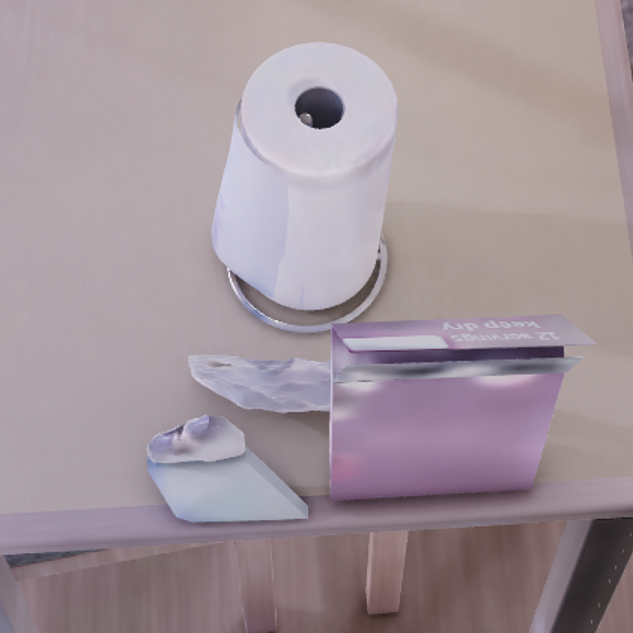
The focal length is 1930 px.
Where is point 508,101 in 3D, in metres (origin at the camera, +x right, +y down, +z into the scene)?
(0.197, -0.220, 1.959)

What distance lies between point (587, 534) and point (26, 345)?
565mm

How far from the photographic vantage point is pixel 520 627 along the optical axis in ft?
8.28

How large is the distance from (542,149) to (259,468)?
45.4 cm

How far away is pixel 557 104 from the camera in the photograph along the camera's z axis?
6.422 ft

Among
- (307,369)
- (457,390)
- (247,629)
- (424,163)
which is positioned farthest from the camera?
(247,629)

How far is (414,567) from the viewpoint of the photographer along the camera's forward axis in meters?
2.56

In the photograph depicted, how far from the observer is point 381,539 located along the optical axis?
224.9 cm

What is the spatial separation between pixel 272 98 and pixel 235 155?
0.218 ft

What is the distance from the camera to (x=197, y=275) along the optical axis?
6.158 ft

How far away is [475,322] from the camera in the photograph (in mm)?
1544

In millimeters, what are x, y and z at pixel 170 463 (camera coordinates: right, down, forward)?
(-130, 131, 1744)

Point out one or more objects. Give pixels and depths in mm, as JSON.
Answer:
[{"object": "crumpled bag", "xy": [275, 390], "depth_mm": 1729}, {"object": "box", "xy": [493, 429], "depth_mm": 1640}, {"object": "paper towel roll", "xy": [278, 194], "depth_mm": 1644}]

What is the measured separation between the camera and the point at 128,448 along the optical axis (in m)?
1.80

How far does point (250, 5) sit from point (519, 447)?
1.968ft

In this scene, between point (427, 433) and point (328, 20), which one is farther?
point (328, 20)

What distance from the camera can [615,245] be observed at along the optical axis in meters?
1.89

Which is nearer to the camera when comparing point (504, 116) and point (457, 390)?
point (457, 390)
